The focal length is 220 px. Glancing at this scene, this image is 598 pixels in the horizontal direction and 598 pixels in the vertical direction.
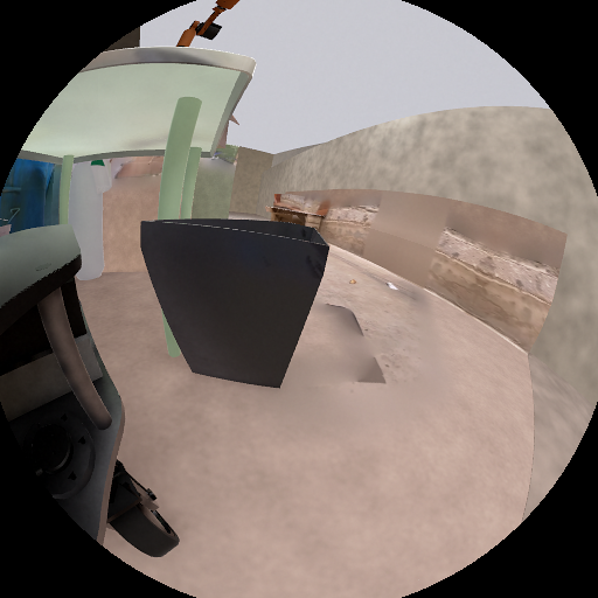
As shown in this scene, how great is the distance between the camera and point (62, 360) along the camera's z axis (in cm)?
7.7

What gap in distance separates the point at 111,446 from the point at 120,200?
1.354 metres

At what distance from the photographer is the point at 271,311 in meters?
0.412

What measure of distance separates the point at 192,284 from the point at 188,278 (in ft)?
0.044

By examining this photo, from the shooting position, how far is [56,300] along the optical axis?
0.231 ft

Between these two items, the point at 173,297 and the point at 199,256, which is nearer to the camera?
the point at 199,256

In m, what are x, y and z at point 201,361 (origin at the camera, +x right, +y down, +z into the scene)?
(-0.247, 0.159, 0.499)

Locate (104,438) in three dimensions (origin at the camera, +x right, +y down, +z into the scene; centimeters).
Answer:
(-16.2, 11.6, 10.2)

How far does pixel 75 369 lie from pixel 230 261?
0.963ft

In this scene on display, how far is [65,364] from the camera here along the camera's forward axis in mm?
79

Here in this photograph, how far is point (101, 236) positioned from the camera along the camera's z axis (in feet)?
2.713

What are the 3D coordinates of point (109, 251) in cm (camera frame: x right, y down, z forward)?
(-114.9, -28.6, 94.3)

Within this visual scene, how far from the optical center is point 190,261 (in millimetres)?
352

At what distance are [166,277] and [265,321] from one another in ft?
0.717

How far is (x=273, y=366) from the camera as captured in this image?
1.645 feet

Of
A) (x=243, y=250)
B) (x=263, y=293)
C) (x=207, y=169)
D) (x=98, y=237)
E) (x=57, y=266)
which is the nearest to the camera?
(x=57, y=266)

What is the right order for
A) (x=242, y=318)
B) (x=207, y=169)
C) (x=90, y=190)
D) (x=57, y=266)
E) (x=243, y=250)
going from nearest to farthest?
(x=57, y=266) → (x=243, y=250) → (x=242, y=318) → (x=90, y=190) → (x=207, y=169)

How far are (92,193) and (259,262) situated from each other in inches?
45.92

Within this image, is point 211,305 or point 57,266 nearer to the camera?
point 57,266

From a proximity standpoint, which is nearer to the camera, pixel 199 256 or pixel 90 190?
pixel 199 256

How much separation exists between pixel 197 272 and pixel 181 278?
0.132 feet

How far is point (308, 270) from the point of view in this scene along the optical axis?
1.201 ft

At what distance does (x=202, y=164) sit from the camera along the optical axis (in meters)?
1.056
